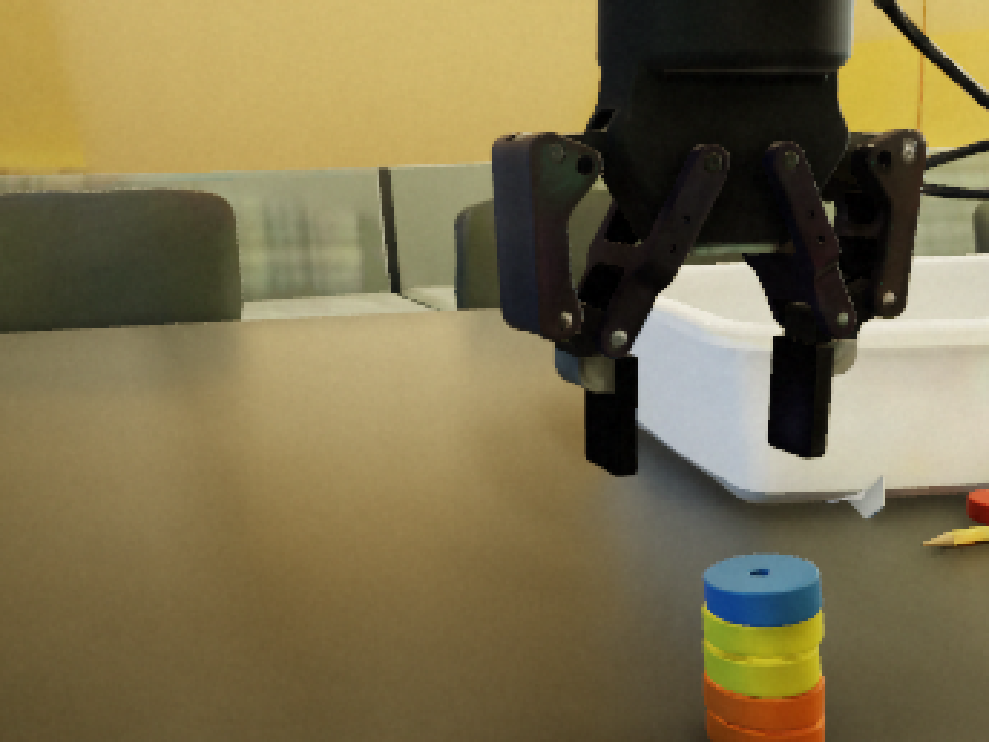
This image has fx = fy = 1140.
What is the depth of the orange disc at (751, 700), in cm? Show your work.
Physical size ≈ 3.5 cm
Edge pixels: (704, 699), (825, 704)
Size in the image = √((825 − 704)² + (704 − 699)²) = 121 px
Depth = focal length × physical size ÷ size in the image = 1140 × 3.5 ÷ 121 = 33.0 cm
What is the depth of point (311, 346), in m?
1.115
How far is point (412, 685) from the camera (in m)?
0.401
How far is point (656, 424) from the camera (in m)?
0.709
